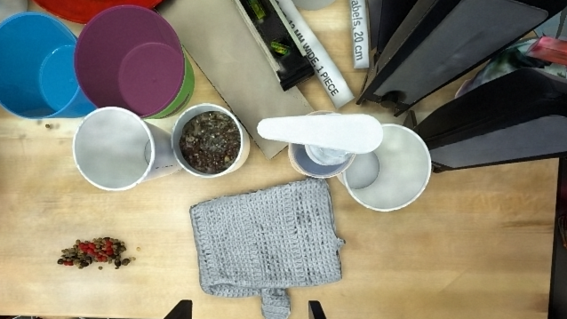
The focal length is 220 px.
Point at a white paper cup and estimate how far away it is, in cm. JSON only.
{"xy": [106, 149], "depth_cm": 23.4}
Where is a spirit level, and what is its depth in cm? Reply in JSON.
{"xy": [262, 4], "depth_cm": 26.2}
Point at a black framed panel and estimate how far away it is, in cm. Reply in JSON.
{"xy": [459, 138], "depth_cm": 17.7}
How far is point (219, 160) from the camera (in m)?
0.251
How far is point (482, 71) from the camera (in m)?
0.219
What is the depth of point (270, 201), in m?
0.284
